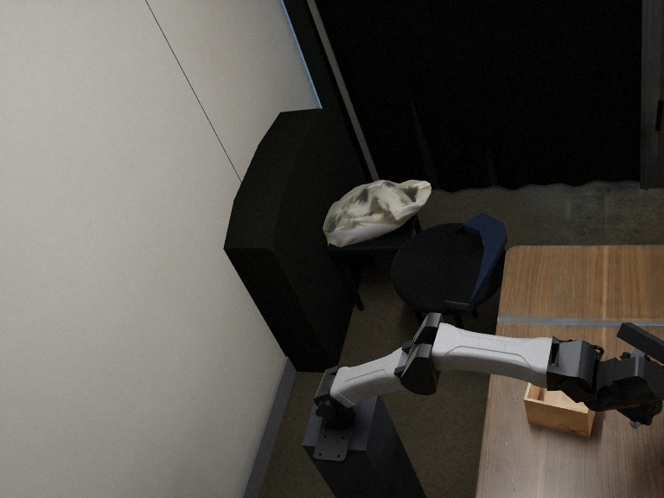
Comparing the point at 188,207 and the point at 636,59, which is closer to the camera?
the point at 188,207

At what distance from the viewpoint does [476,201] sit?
10.125 feet

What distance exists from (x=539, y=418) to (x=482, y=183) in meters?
1.845

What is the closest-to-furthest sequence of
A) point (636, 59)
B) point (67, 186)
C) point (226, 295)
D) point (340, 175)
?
point (67, 186) → point (226, 295) → point (636, 59) → point (340, 175)

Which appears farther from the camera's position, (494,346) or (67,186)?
(67,186)

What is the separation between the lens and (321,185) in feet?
8.485

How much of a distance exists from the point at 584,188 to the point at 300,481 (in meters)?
1.624

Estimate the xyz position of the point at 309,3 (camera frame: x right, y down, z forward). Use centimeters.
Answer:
(-7.9, -88.4, 259.0)

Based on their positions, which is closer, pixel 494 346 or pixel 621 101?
pixel 494 346

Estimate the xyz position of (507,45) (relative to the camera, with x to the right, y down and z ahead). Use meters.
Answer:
(0.624, -0.726, 2.568)

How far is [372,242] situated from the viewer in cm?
256.0

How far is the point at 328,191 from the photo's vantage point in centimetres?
265.6

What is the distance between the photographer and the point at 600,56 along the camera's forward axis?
2.513m

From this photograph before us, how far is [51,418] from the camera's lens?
156.5 cm

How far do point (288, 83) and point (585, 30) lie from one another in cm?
107.9

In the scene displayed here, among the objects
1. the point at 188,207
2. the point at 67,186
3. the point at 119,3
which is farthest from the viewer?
the point at 188,207

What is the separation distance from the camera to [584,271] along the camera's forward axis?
159.4 centimetres

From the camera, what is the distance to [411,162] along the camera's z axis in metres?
3.081

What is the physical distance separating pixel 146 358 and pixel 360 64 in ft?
4.769

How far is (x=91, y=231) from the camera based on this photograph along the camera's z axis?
5.565 ft

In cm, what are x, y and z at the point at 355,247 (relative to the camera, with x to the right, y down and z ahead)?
(8.5, -0.5, 256.7)

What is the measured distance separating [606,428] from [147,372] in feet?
3.725

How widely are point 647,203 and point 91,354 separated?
215.5 cm
